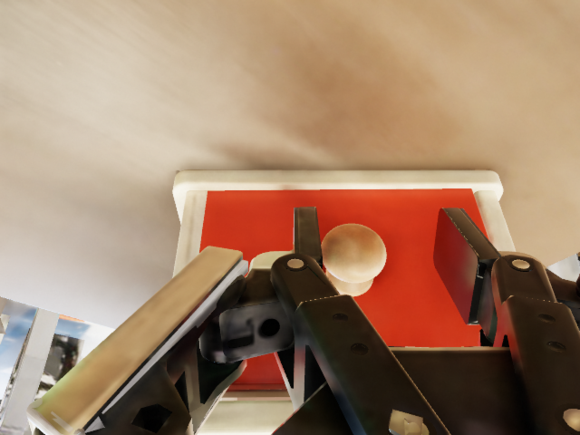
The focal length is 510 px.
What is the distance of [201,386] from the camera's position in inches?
4.62

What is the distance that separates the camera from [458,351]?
3.94 inches

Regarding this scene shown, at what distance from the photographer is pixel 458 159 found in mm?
220

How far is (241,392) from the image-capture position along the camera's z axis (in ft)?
0.561

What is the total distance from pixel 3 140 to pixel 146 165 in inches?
2.27

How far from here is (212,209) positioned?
0.213m

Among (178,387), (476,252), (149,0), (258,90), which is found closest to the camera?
(178,387)

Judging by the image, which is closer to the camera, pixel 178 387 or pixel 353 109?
pixel 178 387

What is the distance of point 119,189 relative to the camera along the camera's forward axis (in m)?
0.234

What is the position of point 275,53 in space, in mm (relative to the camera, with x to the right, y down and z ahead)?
(-5, -58, 178)

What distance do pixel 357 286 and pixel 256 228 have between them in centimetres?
4.9

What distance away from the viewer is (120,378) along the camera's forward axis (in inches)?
3.23

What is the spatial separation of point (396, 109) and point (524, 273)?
9.5 cm

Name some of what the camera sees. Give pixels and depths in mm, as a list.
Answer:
- wooden box [193,209]: 213 mm

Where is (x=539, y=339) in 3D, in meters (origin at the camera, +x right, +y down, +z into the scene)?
(0.045, 0.022, 0.091)

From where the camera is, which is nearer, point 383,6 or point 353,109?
point 383,6

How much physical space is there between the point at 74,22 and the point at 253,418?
0.140m

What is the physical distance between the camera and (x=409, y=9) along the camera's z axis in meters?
0.166
